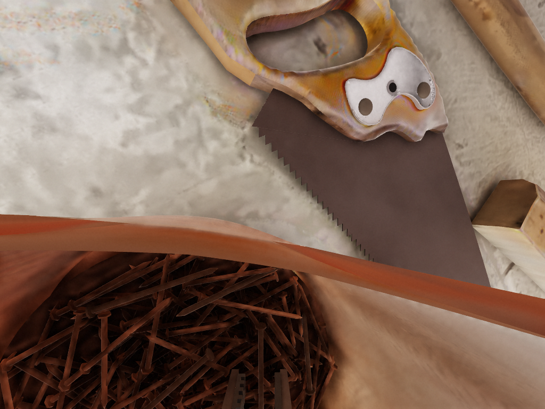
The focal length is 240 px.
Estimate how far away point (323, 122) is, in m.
0.17
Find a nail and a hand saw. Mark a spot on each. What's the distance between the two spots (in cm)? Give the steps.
Nail: pixel (261, 395), depth ≈ 13.6 cm
Hand saw: pixel (364, 104), depth ≈ 15.6 cm
Offset across the image ≈ 18.8 cm
Depth offset = 15.6 - 13.6 = 2.0 cm
Total distance = √(offset across the image² + depth offset²) = √(18.8² + 2.0²) = 18.9 cm
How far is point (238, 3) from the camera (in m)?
0.13
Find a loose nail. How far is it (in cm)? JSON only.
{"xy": [167, 391], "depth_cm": 12.1}
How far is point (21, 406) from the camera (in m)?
0.11
